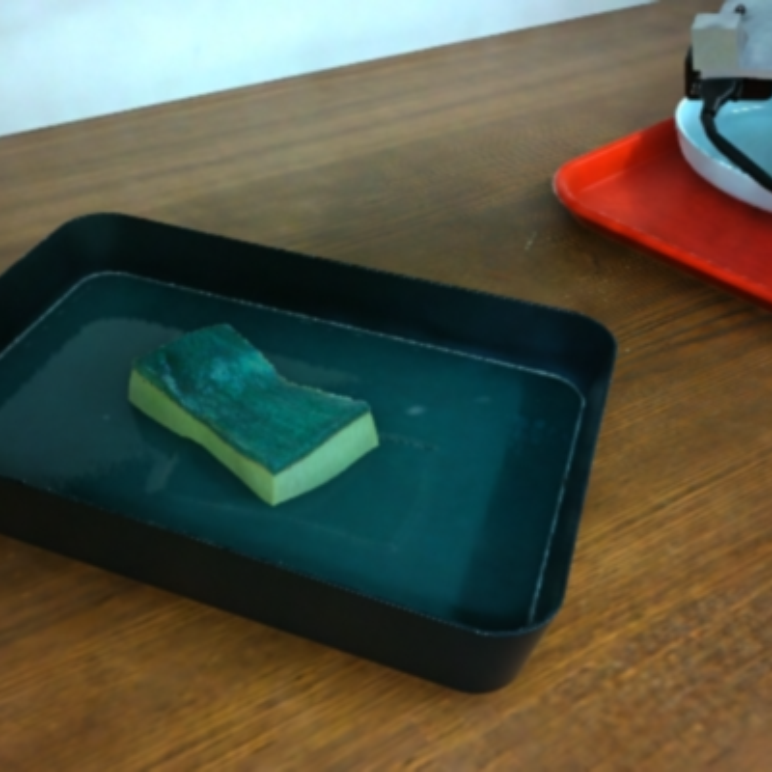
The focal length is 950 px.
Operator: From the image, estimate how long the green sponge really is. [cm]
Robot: 9.9 cm
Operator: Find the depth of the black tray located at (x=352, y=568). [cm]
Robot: 33.7 cm
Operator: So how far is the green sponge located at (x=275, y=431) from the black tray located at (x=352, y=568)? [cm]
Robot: 6.2 cm
